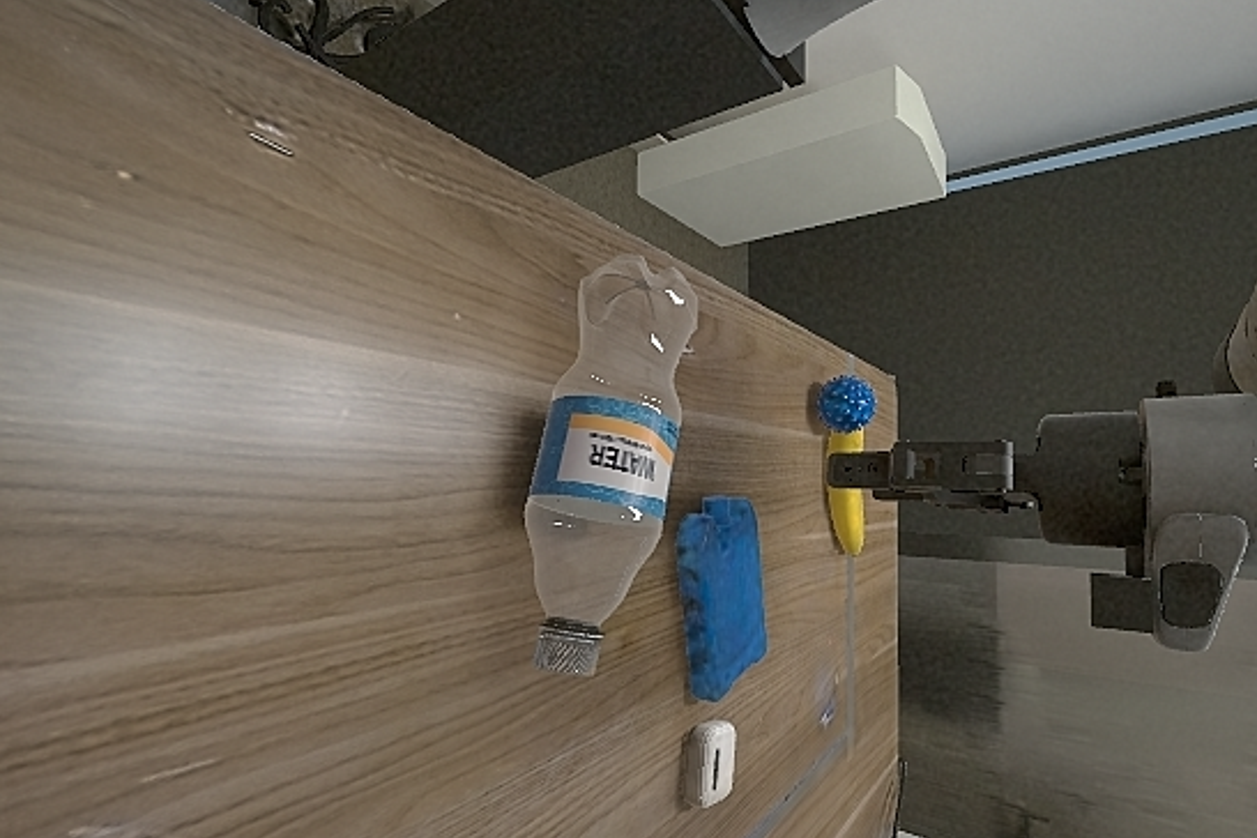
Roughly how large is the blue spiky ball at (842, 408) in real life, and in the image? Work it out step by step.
Physical span ≈ 5.9 cm
Opposite edges: (830, 427), (862, 379)
Span in pixels = √((862 − 830)² + (427 − 379)²) = 58 px
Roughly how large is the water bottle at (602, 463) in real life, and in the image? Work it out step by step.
Physical span ≈ 18.9 cm
Opposite edges: (573, 632), (640, 255)
Span in pixels = √((640 − 573)² + (632 − 255)²) = 383 px
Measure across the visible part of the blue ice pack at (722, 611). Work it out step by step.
Physical span ≈ 14.1 cm
Opposite edges: (713, 497), (729, 690)
Span in pixels = √((729 − 713)² + (690 − 497)²) = 194 px
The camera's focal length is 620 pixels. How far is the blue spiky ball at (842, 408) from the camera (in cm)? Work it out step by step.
Distance = focal length × physical span ÷ span in pixels = 620 × 5.9 ÷ 58 = 63.1 cm
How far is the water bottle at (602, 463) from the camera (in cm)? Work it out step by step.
Distance = focal length × physical span ÷ span in pixels = 620 × 18.9 ÷ 383 = 30.6 cm
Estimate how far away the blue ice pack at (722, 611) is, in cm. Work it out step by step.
Distance = focal length × physical span ÷ span in pixels = 620 × 14.1 ÷ 194 = 45.1 cm
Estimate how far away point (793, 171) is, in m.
1.694
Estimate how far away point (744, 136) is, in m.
1.648
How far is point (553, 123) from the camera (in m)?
0.677
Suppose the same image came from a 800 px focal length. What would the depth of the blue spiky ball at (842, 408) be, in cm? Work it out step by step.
Distance = focal length × physical span ÷ span in pixels = 800 × 5.9 ÷ 58 = 81.4 cm
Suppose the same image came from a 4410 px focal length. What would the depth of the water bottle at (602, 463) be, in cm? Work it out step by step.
Distance = focal length × physical span ÷ span in pixels = 4410 × 18.9 ÷ 383 = 217.6 cm
